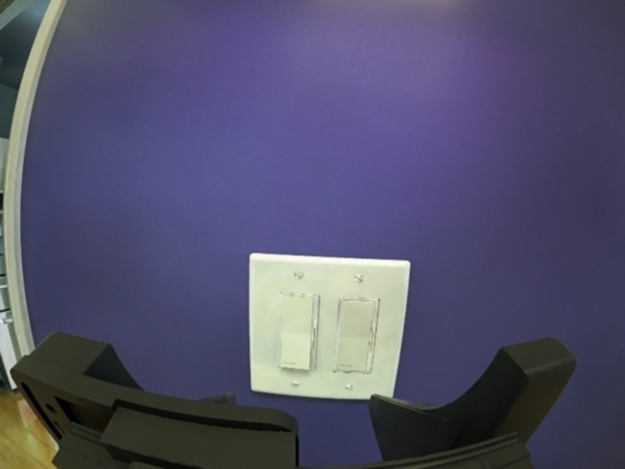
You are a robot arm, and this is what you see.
Question: How far ahead of the fingertips, in the direction they point, is the point at (138, 321) (mm)?
Answer: 106 millimeters

Question: With 80 millimeters more along my pointing direction, would I still be short of the point at (619, 310)? Yes or no?
Answer: no

Question: How far does the point at (194, 393) sit to either side of the jaws (mm)?
Answer: 110 millimeters to the left

Question: The point at (619, 310) sits on which side of the fingers, left or right?
Answer: right

